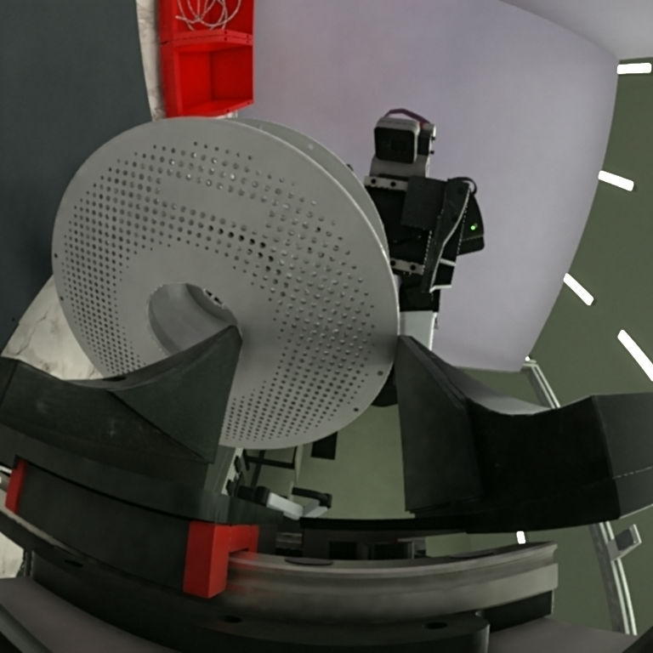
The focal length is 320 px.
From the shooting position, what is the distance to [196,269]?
0.130 m

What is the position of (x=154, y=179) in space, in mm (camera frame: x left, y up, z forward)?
(70, 59, 107)

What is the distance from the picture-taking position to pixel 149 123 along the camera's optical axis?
94mm

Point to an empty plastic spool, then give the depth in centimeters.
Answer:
(110, 321), 15.5 centimeters

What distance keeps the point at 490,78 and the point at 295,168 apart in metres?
0.734

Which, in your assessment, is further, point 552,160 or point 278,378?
point 552,160

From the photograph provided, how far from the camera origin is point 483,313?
0.855 meters

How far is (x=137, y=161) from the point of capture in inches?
4.05

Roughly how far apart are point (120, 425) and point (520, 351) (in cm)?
110.2

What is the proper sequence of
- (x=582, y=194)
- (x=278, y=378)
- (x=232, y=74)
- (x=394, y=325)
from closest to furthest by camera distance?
(x=394, y=325) → (x=278, y=378) → (x=232, y=74) → (x=582, y=194)

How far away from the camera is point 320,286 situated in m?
0.201

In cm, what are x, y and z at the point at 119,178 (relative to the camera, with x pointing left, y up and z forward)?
(8.9, 6.4, 10.7)

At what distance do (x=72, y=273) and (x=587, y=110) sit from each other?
994 mm

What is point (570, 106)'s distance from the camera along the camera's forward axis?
1.577 feet

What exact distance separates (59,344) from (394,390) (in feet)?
1.680

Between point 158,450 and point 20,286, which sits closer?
point 158,450

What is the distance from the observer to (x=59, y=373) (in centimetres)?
24.1

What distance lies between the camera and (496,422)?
0.182 ft
